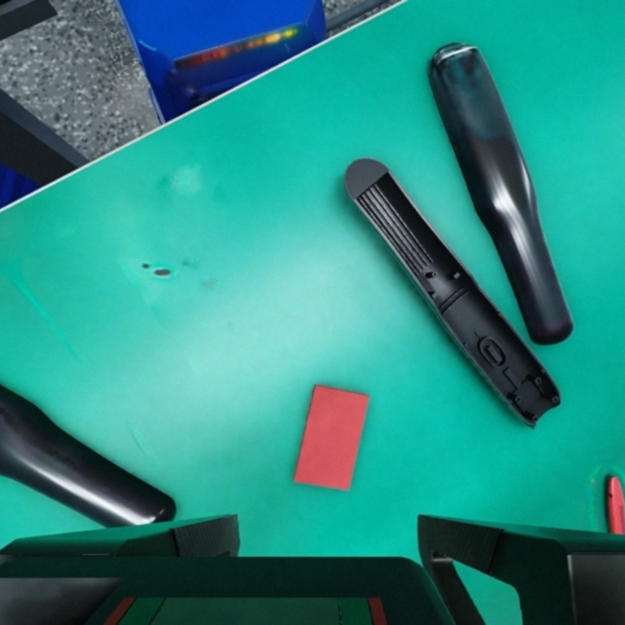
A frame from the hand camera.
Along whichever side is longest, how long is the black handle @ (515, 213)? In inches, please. Roughly 8.9 in at its longest.
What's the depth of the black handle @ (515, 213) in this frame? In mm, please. The depth is 226 mm.
